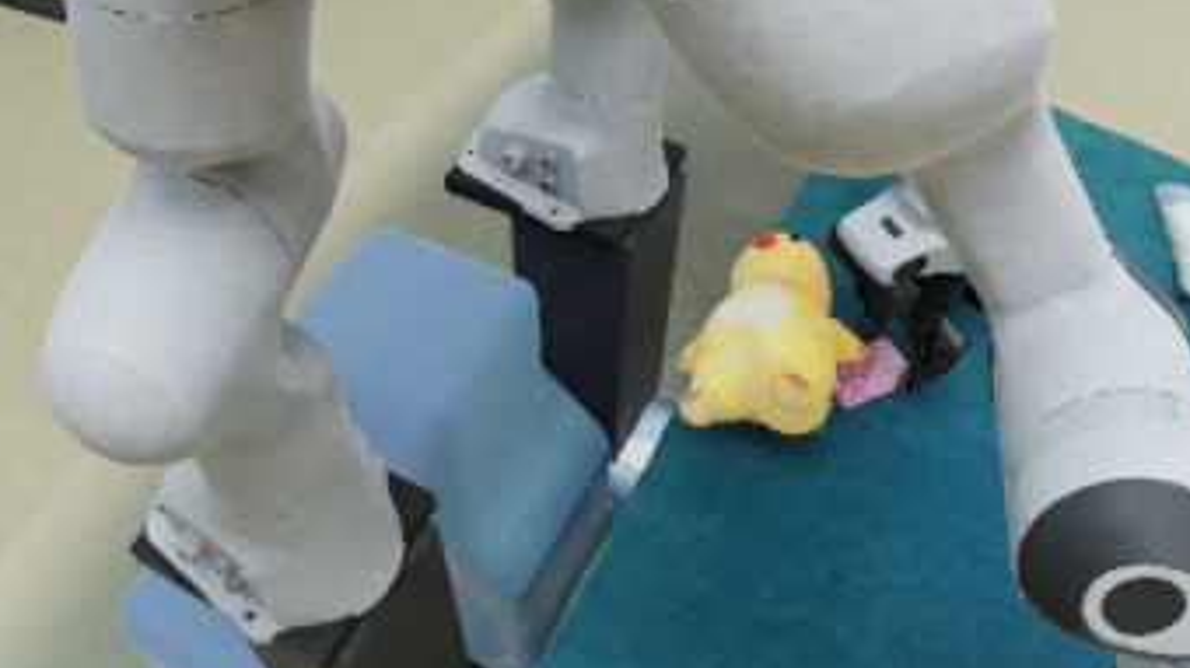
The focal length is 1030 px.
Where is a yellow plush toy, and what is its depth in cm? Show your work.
Position in the image: (782, 309)
Opposite edges: (714, 312), (836, 383)
Apparent size = √((836 − 714)² + (383 − 312)²) = 141 px
Real size ≈ 11.9 cm
Distance from the camera = focal length × real size / apparent size = 1030 × 11.9 / 141 = 86.9 cm
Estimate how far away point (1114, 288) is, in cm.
41.4
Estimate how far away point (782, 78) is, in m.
0.250
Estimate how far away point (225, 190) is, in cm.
46.2
